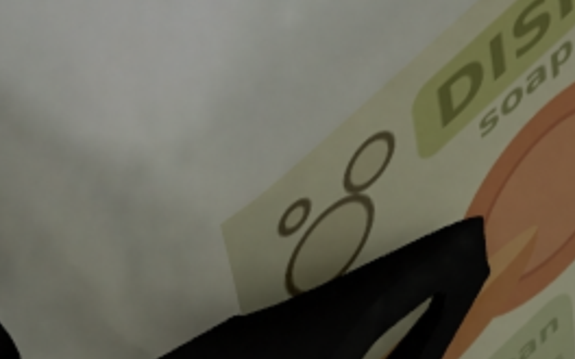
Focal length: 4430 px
Q1. Estimate the true distance between pixel (x=521, y=9) and pixel (x=27, y=20). Use millimeters. Number only.
A1. 71

Q2. What depth does the camera see pixel (x=343, y=109) at? Use millimeters. Number only.
A2. 564

Q3. Could you work out the distance between pixel (x=214, y=238) and pixel (x=495, y=220)? Use millimeters. Number only.
A3. 64

Q4. Please report the distance between the lens and pixel (x=214, y=238). Use millimeters. Number only.
A4. 560

